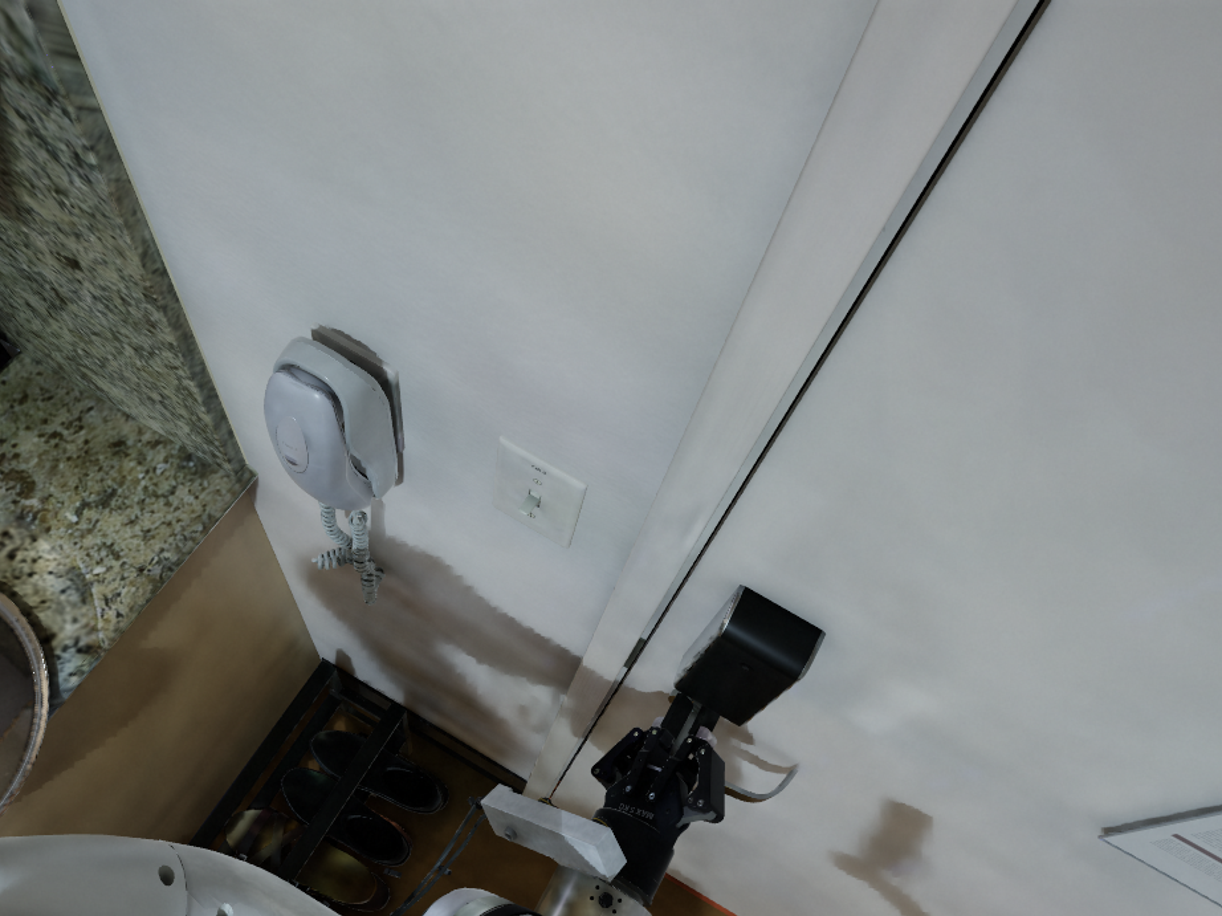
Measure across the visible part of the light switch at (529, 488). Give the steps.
Actual span ≈ 7.1 cm
Endpoints: (495, 469), (579, 517)
Apparent span = √((579 − 495)² + (517 − 469)²) = 97 px
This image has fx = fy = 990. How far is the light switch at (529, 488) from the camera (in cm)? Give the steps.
Distance from the camera = focal length × actual span / apparent span = 990 × 7.1 / 97 = 72.5 cm
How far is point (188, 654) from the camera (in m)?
1.214
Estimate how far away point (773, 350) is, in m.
0.468
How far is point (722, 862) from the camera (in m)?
1.456
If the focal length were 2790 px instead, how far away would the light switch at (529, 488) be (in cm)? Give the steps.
Distance from the camera = focal length × actual span / apparent span = 2790 × 7.1 / 97 = 204.2 cm
